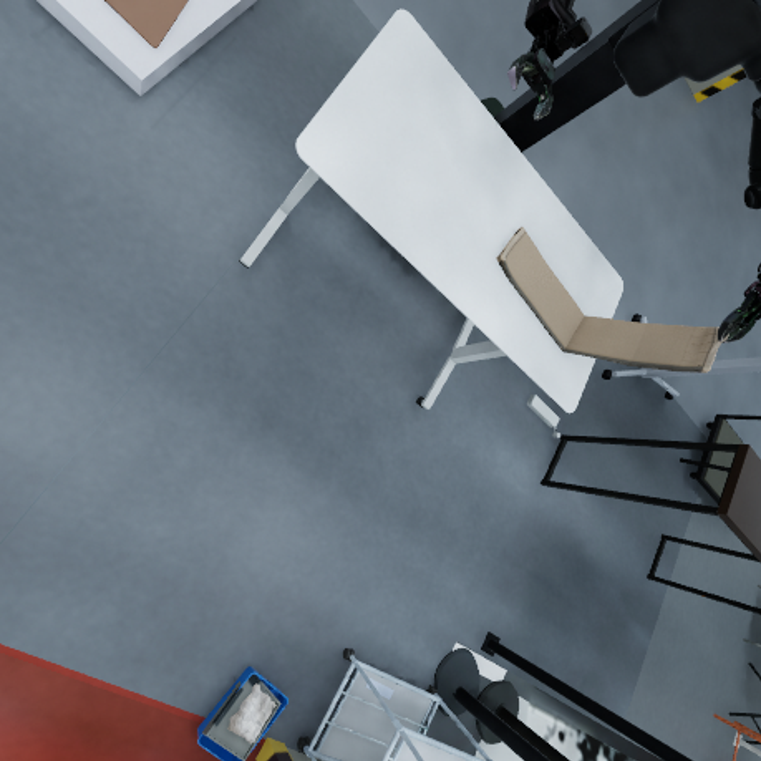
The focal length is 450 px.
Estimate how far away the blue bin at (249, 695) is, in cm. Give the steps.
True span ~ 21.1 cm
Opposite edges: (219, 701), (263, 735)
Span in the image = sqrt((263 - 219)**2 + (735 - 701)**2) = 56 px
Distance from the camera = focal length * true span / span in the image = 450 * 21.1 / 56 = 169.6 cm
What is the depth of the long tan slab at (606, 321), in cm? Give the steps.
True span ~ 64.5 cm
Opposite edges: (500, 268), (706, 372)
Span in the image = sqrt((706 - 500)**2 + (372 - 268)**2) = 231 px
Distance from the camera = focal length * true span / span in the image = 450 * 64.5 / 231 = 125.6 cm
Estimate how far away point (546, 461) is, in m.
2.63
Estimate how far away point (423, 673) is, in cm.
219.2
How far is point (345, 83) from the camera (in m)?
1.16
